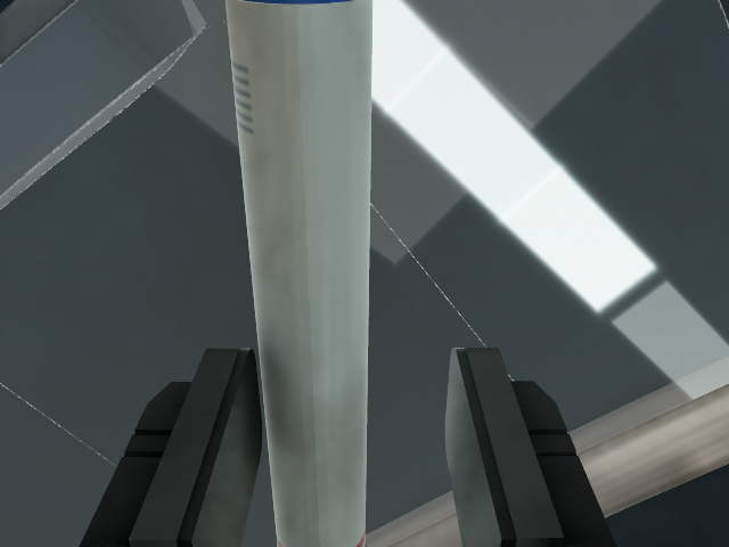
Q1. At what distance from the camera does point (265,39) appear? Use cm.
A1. Approx. 7.3 cm

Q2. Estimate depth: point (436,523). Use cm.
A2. Approx. 14.5 cm

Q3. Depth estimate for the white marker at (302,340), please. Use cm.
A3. Approx. 9.5 cm

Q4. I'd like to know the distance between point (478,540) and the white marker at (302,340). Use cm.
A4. Approx. 3.6 cm

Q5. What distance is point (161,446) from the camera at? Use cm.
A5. Approx. 8.5 cm

